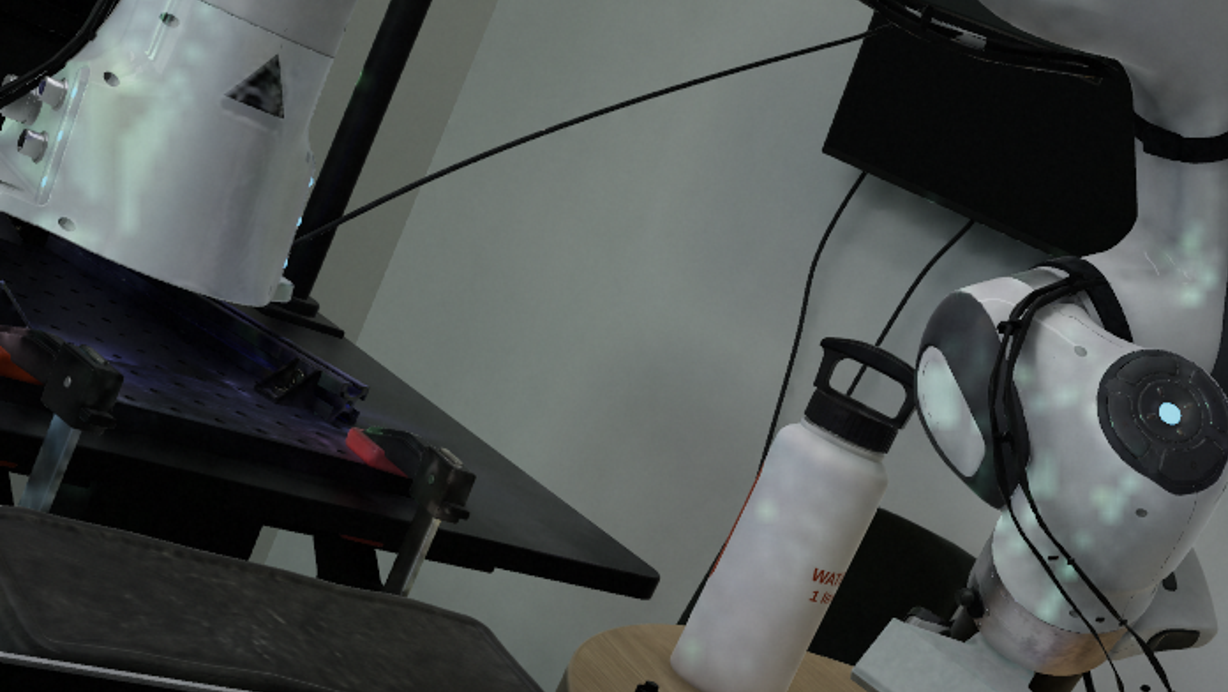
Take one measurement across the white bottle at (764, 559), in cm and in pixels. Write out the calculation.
True span ≈ 8.9 cm
Edges: (727, 541), (834, 594)
Span in pixels = √((834 - 727)² + (594 - 541)²) = 119 px
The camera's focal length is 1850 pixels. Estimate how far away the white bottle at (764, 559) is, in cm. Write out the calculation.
Depth = focal length · true span / span in pixels = 1850 · 8.9 / 119 = 138.4 cm
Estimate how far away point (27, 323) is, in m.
0.941
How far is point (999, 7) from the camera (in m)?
0.821
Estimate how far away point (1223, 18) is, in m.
0.845
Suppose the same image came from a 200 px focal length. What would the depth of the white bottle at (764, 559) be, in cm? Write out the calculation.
Depth = focal length · true span / span in pixels = 200 · 8.9 / 119 = 15.0 cm
